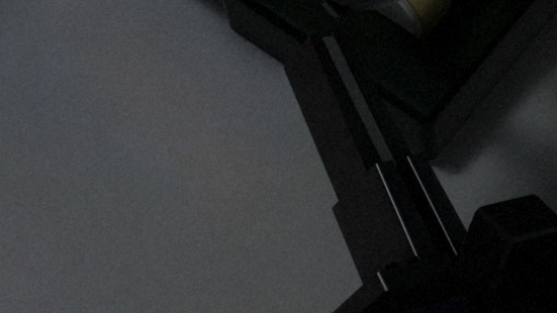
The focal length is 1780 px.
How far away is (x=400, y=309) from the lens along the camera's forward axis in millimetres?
508

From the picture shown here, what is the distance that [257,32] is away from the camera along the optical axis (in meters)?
0.699

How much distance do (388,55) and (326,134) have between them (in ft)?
0.387

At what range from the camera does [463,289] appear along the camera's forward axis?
522mm

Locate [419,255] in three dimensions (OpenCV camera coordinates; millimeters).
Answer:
(41, 29, 524)

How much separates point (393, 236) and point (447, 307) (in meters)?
0.032

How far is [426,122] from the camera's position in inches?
25.70

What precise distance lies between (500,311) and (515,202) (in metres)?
0.031

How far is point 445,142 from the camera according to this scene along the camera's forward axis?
2.235ft

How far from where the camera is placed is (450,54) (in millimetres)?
696

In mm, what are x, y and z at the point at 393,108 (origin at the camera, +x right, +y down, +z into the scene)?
(43, -18, 660)

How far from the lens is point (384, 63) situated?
2.180 feet

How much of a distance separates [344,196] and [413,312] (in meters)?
0.059

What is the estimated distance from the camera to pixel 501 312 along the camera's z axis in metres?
0.504

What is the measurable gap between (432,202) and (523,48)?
0.568 feet

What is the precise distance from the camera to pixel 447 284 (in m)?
0.520

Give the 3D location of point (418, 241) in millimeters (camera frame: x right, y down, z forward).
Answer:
(41, 25, 527)

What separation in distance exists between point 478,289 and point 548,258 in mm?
21
